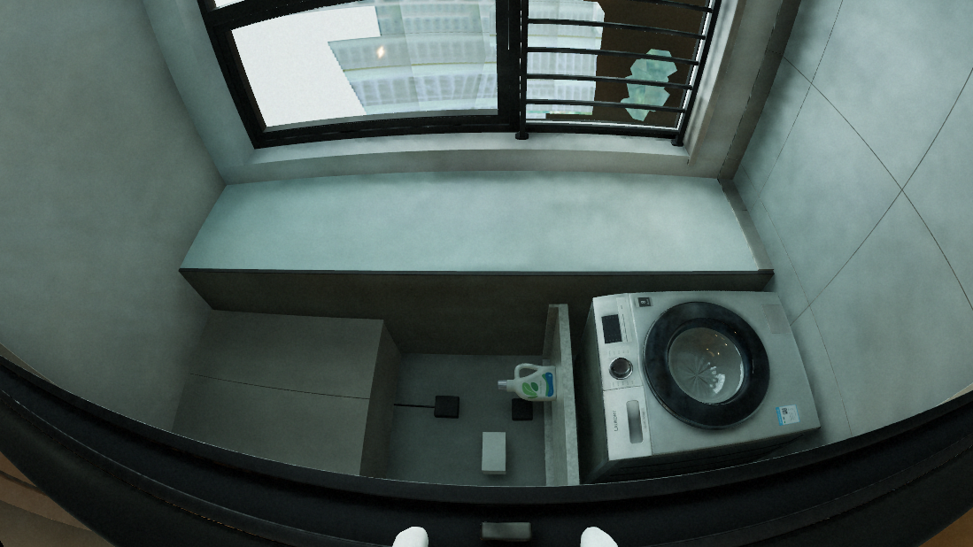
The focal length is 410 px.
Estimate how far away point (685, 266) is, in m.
1.566
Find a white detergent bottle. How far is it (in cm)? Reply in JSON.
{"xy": [541, 390], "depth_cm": 168.3}
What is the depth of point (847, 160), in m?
1.056
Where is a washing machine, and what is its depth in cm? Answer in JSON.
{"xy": [711, 368], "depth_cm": 124.6}
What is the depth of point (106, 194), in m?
1.018
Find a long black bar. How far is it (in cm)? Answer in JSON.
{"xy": [295, 512], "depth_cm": 14.3}
